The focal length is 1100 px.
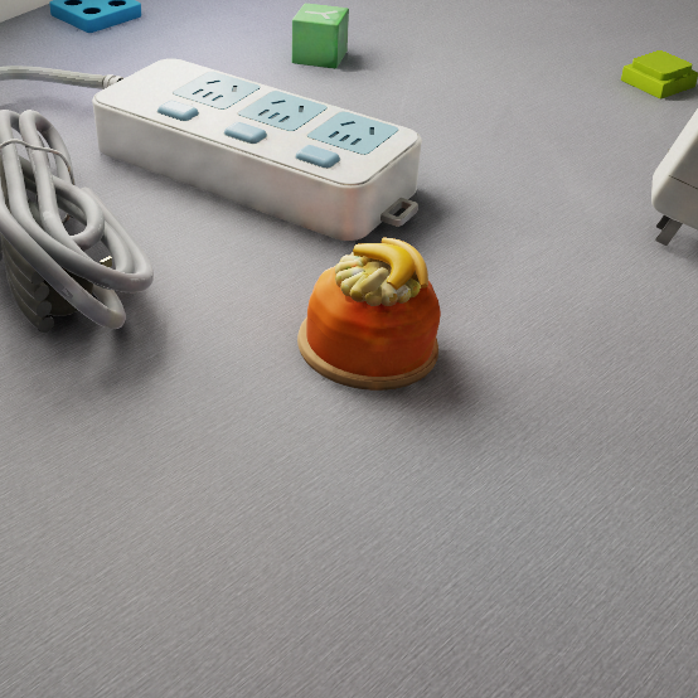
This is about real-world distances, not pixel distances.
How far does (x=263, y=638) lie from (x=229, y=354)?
5.55 inches

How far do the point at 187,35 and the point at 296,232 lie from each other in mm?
249

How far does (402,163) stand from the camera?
527mm

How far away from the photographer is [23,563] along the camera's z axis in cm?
35.9

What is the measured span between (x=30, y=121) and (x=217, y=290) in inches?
5.19

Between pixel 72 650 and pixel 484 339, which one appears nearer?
pixel 72 650

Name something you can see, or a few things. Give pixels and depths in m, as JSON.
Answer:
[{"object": "lime green brick", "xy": [650, 72], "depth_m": 0.658}, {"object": "green cube", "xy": [331, 24], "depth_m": 0.657}, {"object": "orange toy", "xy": [394, 315], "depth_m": 0.427}, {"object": "blue brick plate", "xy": [100, 15], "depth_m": 0.705}, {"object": "white power strip", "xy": [241, 124], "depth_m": 0.537}, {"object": "coiled power strip cable", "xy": [62, 290], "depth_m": 0.423}]

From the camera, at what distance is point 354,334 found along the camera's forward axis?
1.404ft

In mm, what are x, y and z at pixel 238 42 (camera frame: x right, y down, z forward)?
(-71, -198, 703)

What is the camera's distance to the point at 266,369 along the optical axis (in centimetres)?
44.3

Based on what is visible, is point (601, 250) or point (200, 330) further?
point (601, 250)

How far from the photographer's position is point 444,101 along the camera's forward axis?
2.113ft

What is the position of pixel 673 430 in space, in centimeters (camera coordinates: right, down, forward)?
(12.3, 3.1, 42.5)

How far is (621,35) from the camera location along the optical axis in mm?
731

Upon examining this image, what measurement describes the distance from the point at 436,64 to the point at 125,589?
0.44 meters

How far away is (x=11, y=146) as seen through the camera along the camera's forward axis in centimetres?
49.9

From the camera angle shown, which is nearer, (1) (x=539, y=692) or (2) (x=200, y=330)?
(1) (x=539, y=692)

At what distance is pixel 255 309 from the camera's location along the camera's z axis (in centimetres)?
47.5
